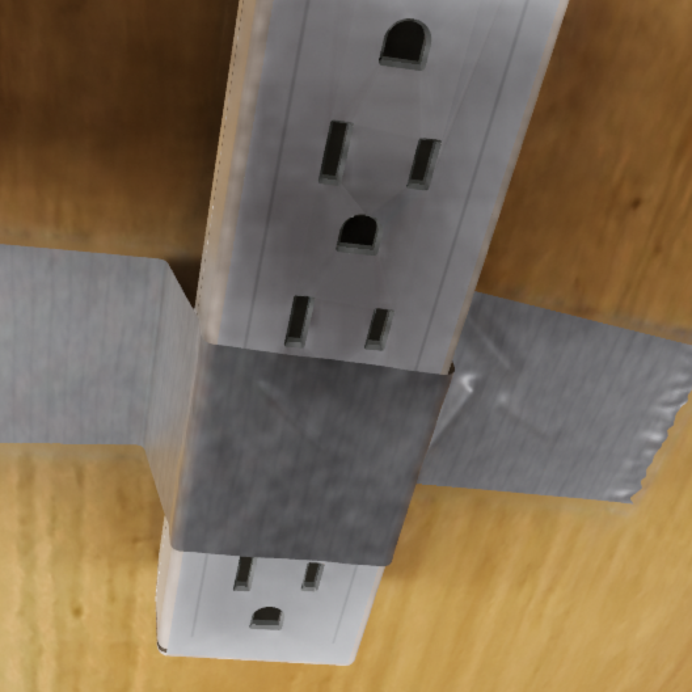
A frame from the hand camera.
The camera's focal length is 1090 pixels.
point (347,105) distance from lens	15 cm
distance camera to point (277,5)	14 cm
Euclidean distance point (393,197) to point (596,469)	10 cm
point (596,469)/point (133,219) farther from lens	point (596,469)
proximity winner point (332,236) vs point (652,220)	point (332,236)
